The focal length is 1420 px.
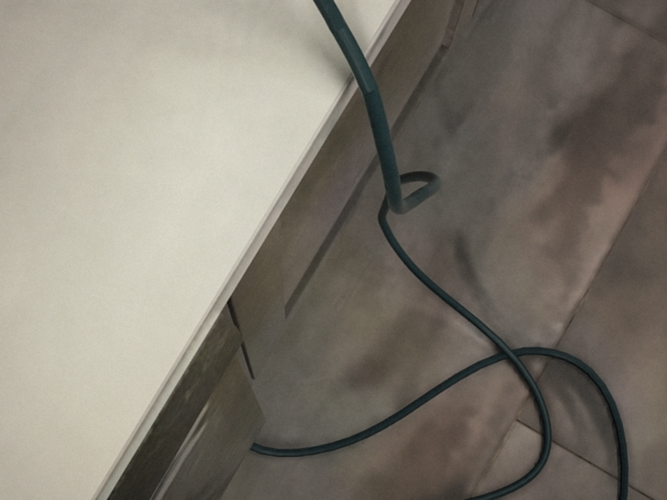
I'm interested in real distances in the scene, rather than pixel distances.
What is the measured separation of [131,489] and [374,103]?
227 mm

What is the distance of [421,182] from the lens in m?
1.563

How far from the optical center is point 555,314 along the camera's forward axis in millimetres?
1540

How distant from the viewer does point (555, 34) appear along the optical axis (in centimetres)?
159.8

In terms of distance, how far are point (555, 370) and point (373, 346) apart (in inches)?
7.77

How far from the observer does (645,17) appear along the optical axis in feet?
5.264

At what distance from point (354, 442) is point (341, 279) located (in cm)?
17.6

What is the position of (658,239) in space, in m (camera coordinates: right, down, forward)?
(0.356, -0.012, 1.558)

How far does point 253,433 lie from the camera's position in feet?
4.366

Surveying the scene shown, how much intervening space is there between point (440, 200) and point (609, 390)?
275mm

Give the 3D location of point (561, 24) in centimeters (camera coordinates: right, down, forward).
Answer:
(25.7, -25.4, 160.0)

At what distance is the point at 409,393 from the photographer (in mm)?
1520

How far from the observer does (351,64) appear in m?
0.673

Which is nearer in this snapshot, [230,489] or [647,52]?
[230,489]

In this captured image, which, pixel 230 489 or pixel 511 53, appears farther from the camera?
pixel 511 53

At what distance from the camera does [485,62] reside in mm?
1590

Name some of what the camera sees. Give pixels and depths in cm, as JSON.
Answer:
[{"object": "power cord", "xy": [424, 278], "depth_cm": 149.1}]
